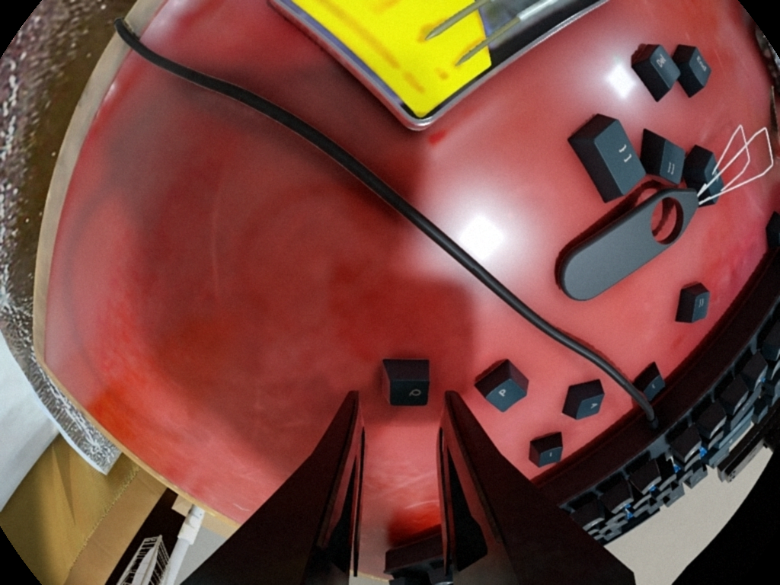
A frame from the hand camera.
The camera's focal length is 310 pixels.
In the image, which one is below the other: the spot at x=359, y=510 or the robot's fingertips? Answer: In the image, the spot at x=359, y=510 is below the robot's fingertips.
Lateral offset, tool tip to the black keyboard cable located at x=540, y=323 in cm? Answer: Probably 5.2 cm to the right.
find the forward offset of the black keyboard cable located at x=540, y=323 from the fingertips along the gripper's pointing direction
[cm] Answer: That'd be 1.9 cm.
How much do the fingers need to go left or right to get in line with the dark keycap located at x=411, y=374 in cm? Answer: Looks like 0.4 cm to the right.
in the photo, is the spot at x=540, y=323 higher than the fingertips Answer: Yes.
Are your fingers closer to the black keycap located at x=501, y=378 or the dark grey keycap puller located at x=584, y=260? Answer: The black keycap is nearest.
